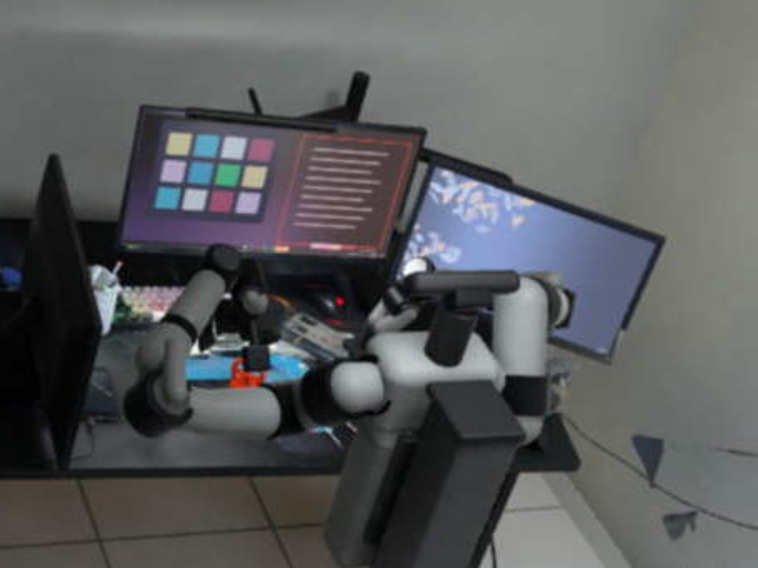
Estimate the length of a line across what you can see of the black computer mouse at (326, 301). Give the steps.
True size: about 11.0 cm
Edge pixels: (306, 286), (349, 318)
Size in the image = sqrt((349 - 306)^2 + (318 - 286)^2) = 54 px
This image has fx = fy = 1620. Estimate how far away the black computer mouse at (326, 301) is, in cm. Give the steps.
Depth = focal length * true size / size in the image = 1620 * 11.0 / 54 = 330.0 cm
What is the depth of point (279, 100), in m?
3.419
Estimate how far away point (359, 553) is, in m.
2.610
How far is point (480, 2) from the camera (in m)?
3.428
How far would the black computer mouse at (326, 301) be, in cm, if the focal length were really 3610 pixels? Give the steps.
Depth = focal length * true size / size in the image = 3610 * 11.0 / 54 = 735.4 cm
